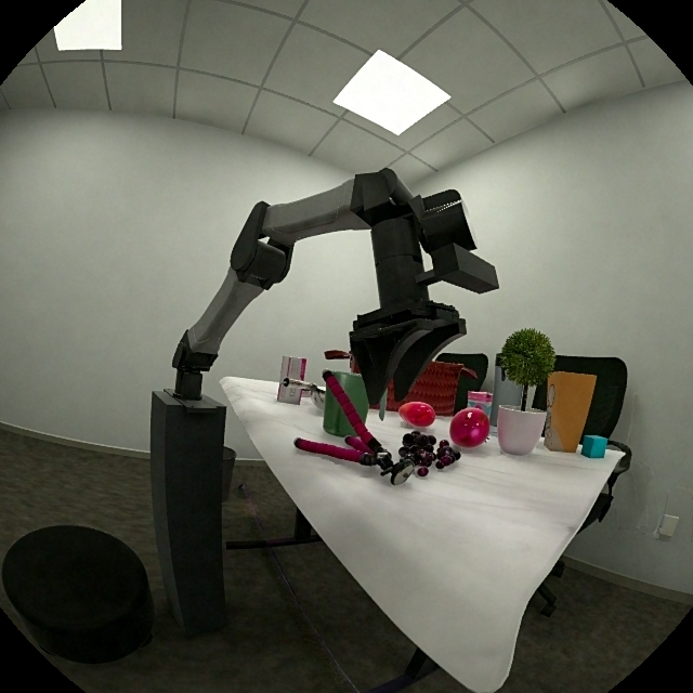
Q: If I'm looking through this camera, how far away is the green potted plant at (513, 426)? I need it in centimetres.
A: 45.9 cm.
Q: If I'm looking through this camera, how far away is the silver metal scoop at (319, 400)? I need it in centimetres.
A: 70.2 cm.
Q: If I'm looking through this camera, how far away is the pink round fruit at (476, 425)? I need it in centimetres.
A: 47.4 cm.
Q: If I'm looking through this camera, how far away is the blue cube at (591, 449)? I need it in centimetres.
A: 42.3 cm.
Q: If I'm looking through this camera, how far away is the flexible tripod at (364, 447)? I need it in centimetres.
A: 38.8 cm.
